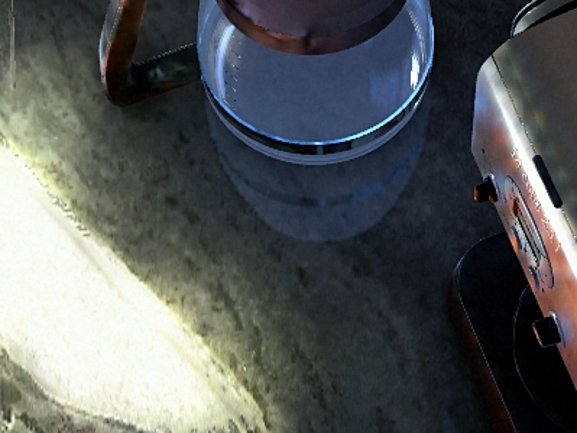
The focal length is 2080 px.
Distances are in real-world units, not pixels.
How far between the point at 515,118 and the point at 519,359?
28.9 centimetres

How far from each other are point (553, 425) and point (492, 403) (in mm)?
45

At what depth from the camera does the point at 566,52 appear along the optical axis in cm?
104.1

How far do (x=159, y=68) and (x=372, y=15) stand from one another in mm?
199

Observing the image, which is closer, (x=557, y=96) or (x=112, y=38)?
(x=557, y=96)

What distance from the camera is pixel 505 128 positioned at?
1060 mm

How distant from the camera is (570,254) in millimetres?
1025

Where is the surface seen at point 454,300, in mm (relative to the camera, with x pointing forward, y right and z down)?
(1337, 106, 53)

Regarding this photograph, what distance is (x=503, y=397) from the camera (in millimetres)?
1298

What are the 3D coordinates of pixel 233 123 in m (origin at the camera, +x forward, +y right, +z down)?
(1.380, -0.036, -0.061)

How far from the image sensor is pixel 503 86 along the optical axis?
1.057m

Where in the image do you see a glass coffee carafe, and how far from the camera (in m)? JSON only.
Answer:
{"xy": [357, 109], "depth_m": 1.332}

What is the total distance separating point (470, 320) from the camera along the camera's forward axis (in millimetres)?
1319

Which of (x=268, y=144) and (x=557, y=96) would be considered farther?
(x=268, y=144)

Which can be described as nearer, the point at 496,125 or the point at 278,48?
the point at 496,125

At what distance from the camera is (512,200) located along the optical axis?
3.569ft

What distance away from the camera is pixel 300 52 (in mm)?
1275

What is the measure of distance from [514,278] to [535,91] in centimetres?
30.6
